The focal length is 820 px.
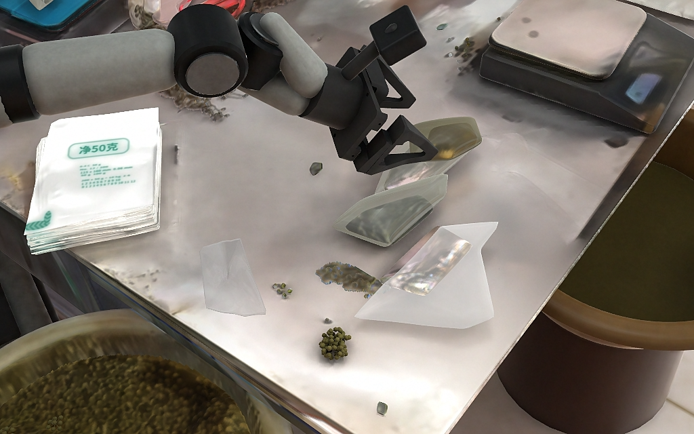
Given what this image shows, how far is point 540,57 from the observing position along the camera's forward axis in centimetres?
96.4

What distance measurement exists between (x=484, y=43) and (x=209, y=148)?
37.9 centimetres

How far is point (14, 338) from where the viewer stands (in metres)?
1.08

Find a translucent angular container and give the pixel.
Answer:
(390, 220)

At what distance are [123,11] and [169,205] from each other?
1.126 feet

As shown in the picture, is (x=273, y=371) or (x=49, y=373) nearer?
(x=273, y=371)

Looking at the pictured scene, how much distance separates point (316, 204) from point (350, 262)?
87 millimetres

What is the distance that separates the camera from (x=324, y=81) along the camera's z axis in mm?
758

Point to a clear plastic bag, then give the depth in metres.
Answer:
[243, 296], 0.807 metres

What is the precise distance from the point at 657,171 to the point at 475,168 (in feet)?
1.06

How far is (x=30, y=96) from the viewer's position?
0.67m

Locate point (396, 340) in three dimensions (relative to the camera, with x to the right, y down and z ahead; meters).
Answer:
(0.047, 0.117, 0.779)

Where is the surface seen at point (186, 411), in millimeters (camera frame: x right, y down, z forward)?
(-168, 203, 855)

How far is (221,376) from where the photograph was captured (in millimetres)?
868

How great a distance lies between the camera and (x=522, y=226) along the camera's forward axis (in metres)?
0.86

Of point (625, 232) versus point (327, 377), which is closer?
point (327, 377)

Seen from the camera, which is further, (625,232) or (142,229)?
(625,232)

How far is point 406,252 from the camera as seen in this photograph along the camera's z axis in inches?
33.29

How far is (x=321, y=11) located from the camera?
111.1cm

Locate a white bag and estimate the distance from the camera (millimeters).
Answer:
(79,157), 886 millimeters

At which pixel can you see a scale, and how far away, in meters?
(664, 70), 0.979 meters
